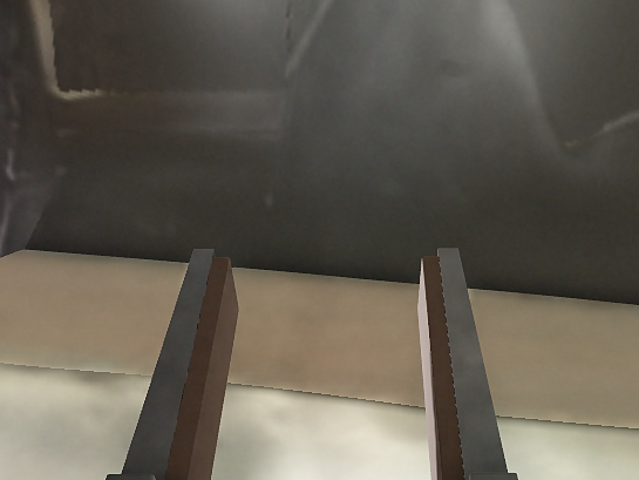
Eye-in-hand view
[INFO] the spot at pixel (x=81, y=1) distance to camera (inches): 10
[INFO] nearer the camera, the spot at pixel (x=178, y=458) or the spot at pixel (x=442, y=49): spot at pixel (x=178, y=458)
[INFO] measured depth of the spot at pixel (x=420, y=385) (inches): 7
